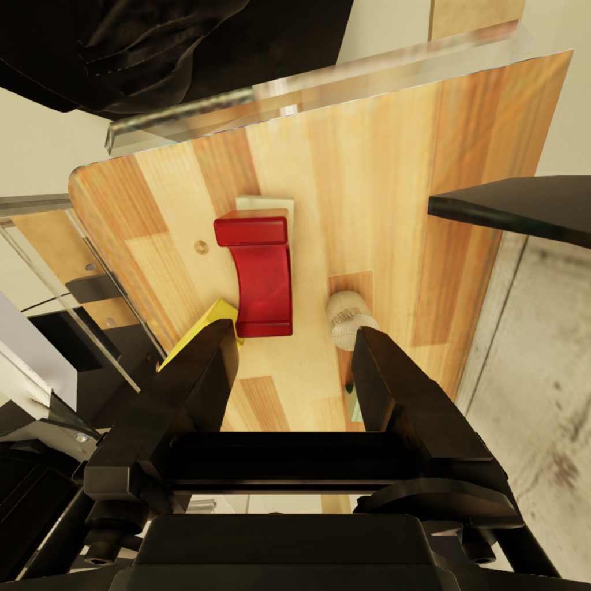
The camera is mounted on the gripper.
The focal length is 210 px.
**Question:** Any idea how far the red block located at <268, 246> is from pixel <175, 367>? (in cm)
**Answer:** 6.0 cm

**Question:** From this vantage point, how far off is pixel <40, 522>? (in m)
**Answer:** The camera is 0.174 m from pixel <40, 522>.

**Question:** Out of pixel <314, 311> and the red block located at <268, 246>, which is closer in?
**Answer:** The red block located at <268, 246>, it seems.

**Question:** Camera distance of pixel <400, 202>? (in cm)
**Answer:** 11.8 cm from the camera.

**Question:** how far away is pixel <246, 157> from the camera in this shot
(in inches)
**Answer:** The depth is 4.3 in.

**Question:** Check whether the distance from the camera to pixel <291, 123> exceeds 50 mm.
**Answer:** yes

